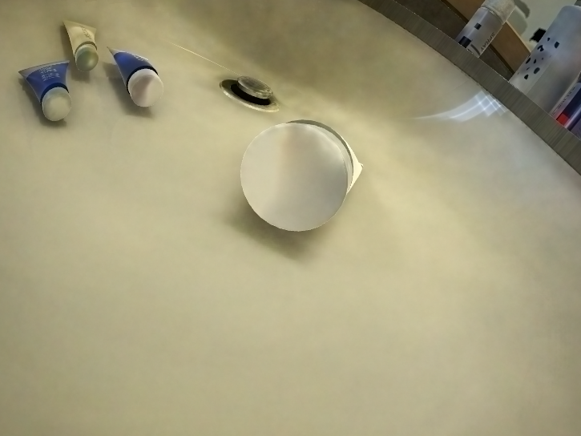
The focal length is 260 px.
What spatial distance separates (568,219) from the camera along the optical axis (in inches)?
3.59

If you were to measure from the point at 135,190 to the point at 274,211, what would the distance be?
48 mm

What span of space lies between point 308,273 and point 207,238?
0.108 ft

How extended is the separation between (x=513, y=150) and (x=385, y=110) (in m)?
0.123

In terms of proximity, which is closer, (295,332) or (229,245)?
(295,332)

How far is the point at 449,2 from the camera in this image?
23.2 cm

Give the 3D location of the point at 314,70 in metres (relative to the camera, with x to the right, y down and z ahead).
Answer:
(0.024, -0.154, 0.243)

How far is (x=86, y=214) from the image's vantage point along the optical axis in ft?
0.180

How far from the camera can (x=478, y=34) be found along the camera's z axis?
19.2 cm

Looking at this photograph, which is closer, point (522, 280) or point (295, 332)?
point (295, 332)

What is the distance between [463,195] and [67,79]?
0.275m

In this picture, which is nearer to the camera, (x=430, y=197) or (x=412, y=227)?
(x=412, y=227)

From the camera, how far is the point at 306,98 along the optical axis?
0.254 metres

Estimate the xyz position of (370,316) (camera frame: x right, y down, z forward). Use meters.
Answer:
(0.022, 0.027, 0.067)

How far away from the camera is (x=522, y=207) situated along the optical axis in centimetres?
12.7

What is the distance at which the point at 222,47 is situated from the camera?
23.0 centimetres

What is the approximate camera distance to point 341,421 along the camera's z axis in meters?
0.030
